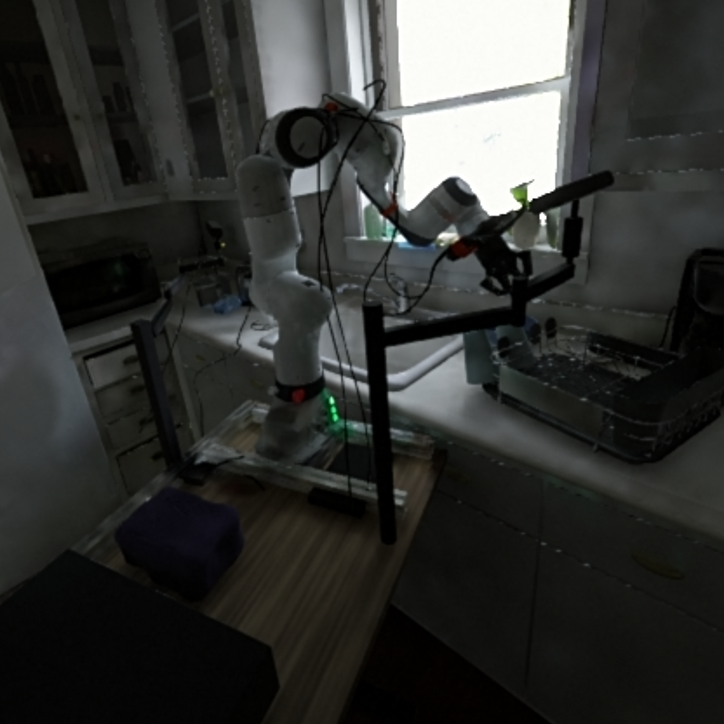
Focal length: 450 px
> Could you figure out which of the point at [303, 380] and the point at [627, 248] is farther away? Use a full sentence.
Of the point at [303, 380] and the point at [627, 248], the more remote from the camera is the point at [627, 248].
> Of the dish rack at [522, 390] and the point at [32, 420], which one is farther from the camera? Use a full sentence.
In terms of distance to the camera, between the point at [32, 420] and the dish rack at [522, 390] the larger belongs to the point at [32, 420].
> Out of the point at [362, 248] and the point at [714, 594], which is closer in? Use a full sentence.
Of the two, the point at [362, 248] and the point at [714, 594], the one nearest the camera is the point at [714, 594].
